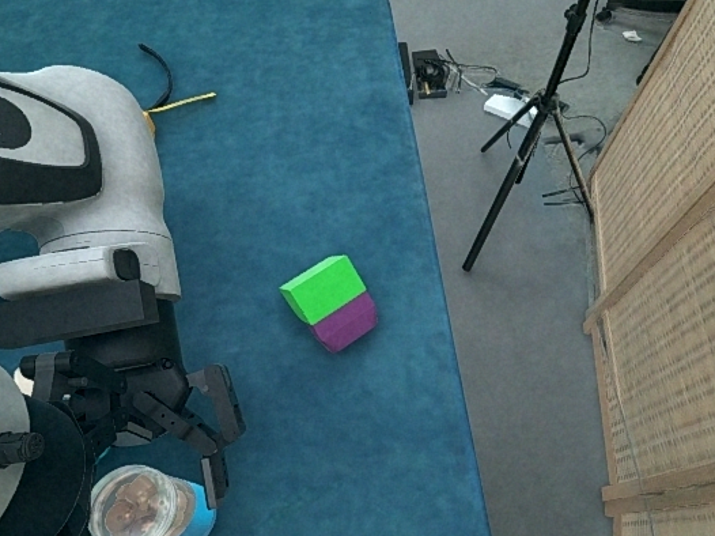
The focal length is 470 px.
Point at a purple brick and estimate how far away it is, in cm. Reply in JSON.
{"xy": [337, 332], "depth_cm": 44.8}
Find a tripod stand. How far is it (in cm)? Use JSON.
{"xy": [545, 95], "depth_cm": 108.7}
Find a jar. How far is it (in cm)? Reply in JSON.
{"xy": [185, 531], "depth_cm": 34.3}
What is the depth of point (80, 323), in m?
0.287
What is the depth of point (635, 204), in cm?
116.8
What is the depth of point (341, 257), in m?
0.445
